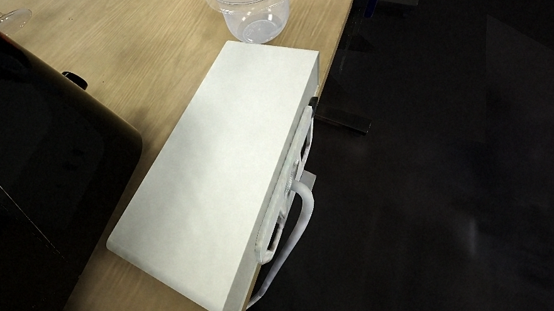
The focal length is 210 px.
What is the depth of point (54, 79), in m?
0.124
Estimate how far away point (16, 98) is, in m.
0.104
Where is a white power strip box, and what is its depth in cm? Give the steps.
Pixel: (210, 190)
Edge pixels: (168, 285), (309, 50)
Apparent size = √((309 − 168)² + (285 − 50)²) = 274 px
Actual size ≈ 16.2 cm
Depth = focal length × actual size / apparent size = 210 × 16.2 / 274 = 12.4 cm
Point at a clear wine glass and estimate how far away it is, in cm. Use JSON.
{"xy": [11, 20], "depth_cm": 35.4}
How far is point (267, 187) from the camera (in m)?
0.111
